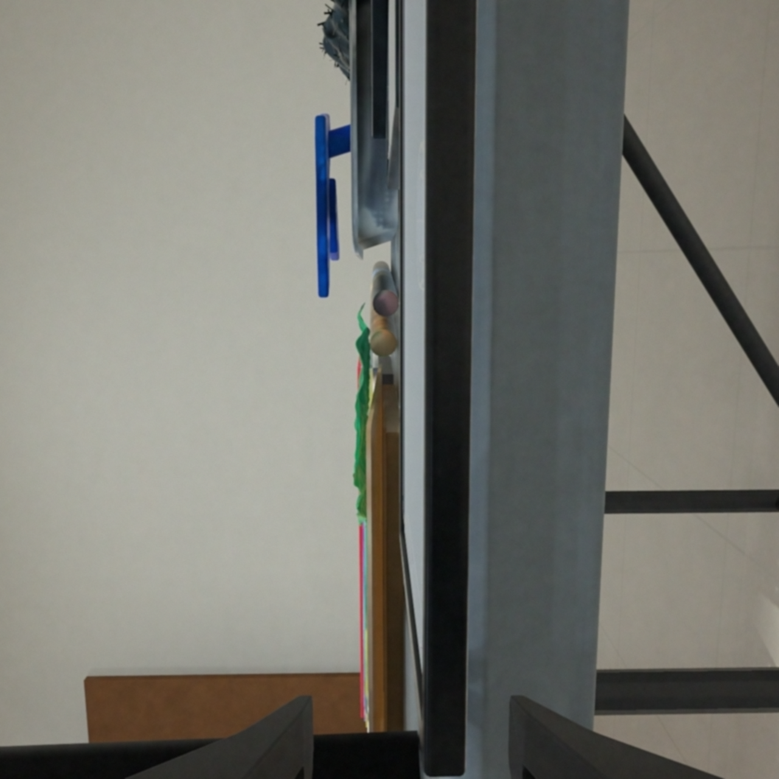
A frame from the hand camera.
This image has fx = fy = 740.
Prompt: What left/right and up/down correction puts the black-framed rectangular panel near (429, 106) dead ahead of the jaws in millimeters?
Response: 4 mm right and 122 mm up.

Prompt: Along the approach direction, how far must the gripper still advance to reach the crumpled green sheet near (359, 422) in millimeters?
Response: 379 mm.

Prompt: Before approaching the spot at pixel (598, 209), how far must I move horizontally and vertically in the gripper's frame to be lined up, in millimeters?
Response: 50 mm right and 107 mm up.

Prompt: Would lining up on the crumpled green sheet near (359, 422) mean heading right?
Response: No.

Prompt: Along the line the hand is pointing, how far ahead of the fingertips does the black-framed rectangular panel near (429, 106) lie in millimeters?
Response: 14 mm.

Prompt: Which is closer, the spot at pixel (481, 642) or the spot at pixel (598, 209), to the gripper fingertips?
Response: The spot at pixel (481, 642).

